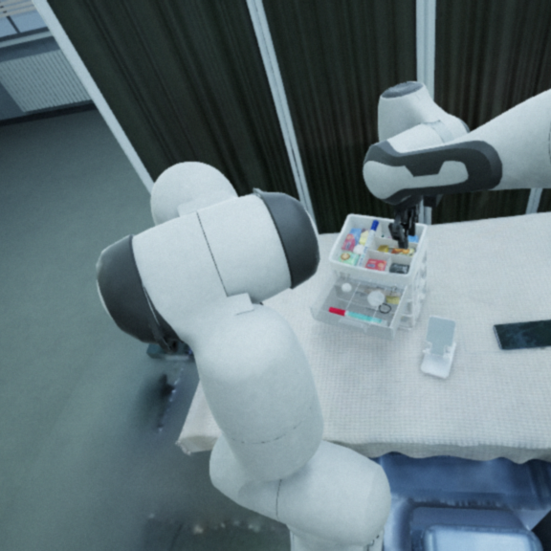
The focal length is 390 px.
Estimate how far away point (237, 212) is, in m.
0.369
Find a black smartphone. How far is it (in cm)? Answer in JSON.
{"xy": [543, 329], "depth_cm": 96.4}
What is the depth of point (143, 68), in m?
1.085
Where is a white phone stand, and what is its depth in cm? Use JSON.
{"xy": [438, 341], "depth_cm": 92.6}
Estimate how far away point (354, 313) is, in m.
0.934
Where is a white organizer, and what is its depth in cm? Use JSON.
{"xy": [415, 287], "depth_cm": 97.0}
